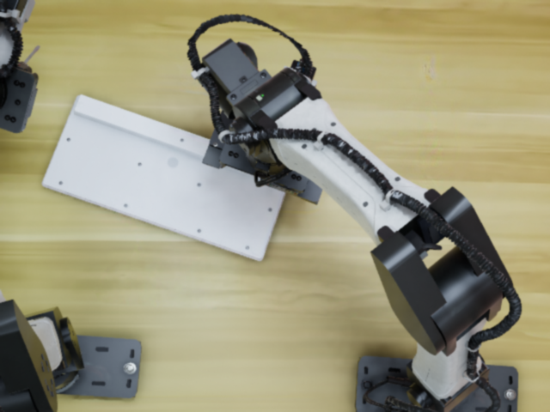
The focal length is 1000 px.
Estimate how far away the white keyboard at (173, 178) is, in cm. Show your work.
True size ~ 28.4 cm
Edges: (59, 139), (277, 215)
Apparent size = sqrt((277 - 59)**2 + (215 - 139)**2) = 231 px
Depth = focal length * true size / apparent size = 1000 * 28.4 / 231 = 122.9 cm
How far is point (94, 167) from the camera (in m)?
1.231
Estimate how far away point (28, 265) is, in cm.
121.2
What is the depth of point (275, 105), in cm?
94.8
